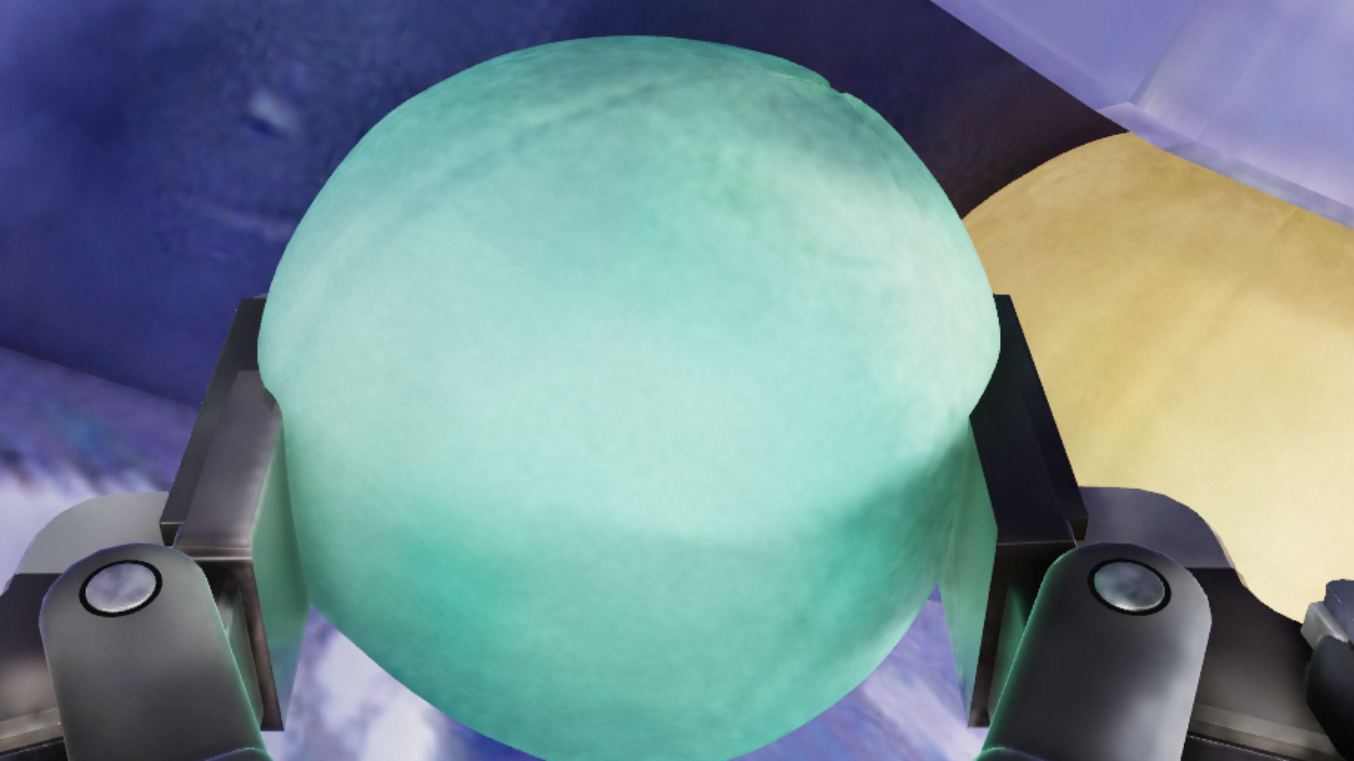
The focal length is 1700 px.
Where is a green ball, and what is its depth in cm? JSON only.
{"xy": [577, 342], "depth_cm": 12.9}
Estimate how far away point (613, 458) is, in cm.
12.9
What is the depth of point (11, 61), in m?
0.180
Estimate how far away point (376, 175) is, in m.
0.142
